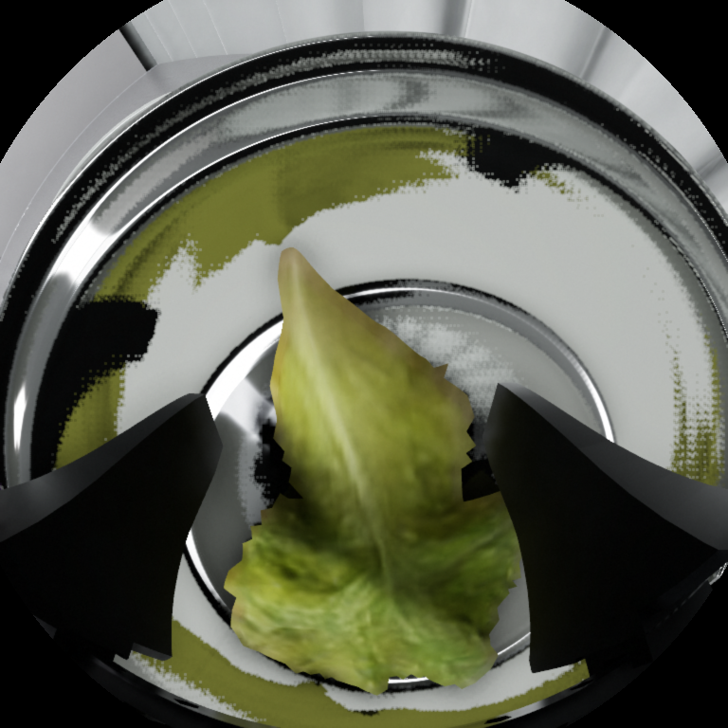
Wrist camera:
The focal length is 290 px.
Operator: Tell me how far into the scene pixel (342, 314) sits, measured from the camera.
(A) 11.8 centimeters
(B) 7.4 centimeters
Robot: B
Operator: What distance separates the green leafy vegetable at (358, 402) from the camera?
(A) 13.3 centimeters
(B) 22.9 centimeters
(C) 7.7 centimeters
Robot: C
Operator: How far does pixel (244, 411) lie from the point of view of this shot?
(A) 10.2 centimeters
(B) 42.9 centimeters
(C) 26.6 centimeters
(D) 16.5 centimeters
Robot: A
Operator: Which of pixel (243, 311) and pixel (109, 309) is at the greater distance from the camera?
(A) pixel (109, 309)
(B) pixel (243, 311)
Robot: B
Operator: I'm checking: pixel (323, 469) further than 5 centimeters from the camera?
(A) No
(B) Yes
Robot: B
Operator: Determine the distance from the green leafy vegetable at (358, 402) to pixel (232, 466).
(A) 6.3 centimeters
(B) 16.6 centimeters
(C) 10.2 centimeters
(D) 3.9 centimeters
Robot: A
